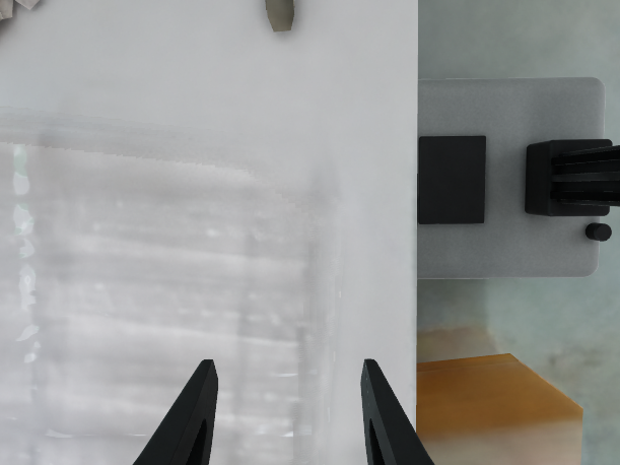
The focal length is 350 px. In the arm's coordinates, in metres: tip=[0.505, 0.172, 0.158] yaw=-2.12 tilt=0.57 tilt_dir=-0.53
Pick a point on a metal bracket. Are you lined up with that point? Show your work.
Metal bracket: at (280, 16)
Going straight down, the gripper lands at: (297, 279)
Error right in the image ≈ -0.009 m
Error up in the image ≈ 0.156 m
Image right, in the arm's axes = (cos(yaw), sin(yaw)) = (cos(-2.12), sin(-2.12)) = (-0.522, -0.853)
Image up, in the arm's axes = (-sin(yaw), cos(yaw)) = (0.853, -0.522)
Move = error right × image right + error up × image up = -0.009 × (-0.522, -0.853) + 0.156 × (0.853, -0.522) = (0.138, -0.074) m
Goal = tip + move = (0.505, 0.172) + (0.138, -0.074) = (0.643, 0.098) m
Length of the move = √(0.138² + (-0.074)²) = 0.157 m
Lined up (within 0.02 m)? 0.157 ≥ 0.02, so no
